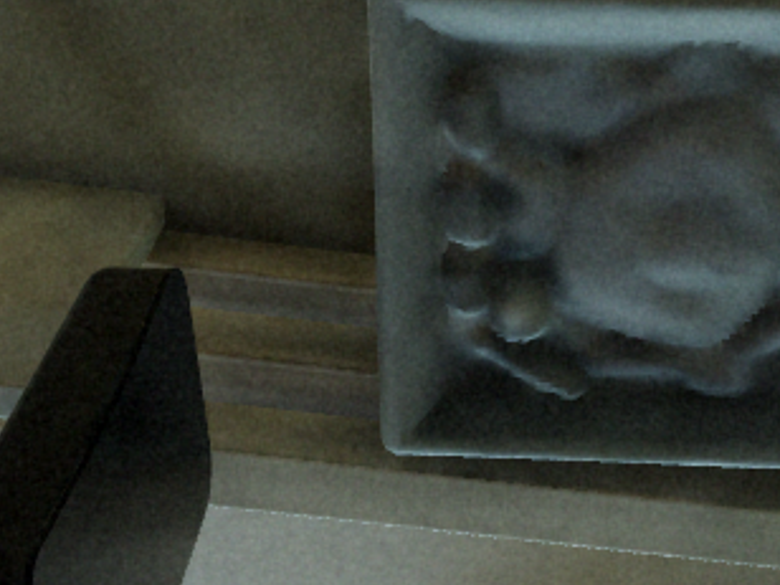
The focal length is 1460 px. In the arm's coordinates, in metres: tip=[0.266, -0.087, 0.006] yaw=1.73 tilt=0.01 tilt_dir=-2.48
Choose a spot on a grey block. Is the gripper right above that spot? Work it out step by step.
Grey block: at (588, 51)
Going straight down, the gripper lands at: (646, 194)
Offset right in the image: about -0.006 m
Offset up in the image: about 0.014 m
Image right, in the arm's axes = (cos(yaw), sin(yaw)) = (cos(1.73), sin(1.73)) = (-0.159, 0.987)
Image up, in the arm's axes = (-sin(yaw), cos(yaw)) = (-0.987, -0.159)
Move = offset right * image right + offset up * image up = -0.006 * (-0.159, 0.987) + 0.014 * (-0.987, -0.159) = (-0.013, -0.008) m
Target = tip + move = (0.266, -0.087) + (-0.013, -0.008) = (0.253, -0.095) m
Length of the move = sqrt((-0.013)^2 + (-0.008)^2) = 0.015 m
Lined up (within 0.02 m)? 0.015 < 0.02, so yes
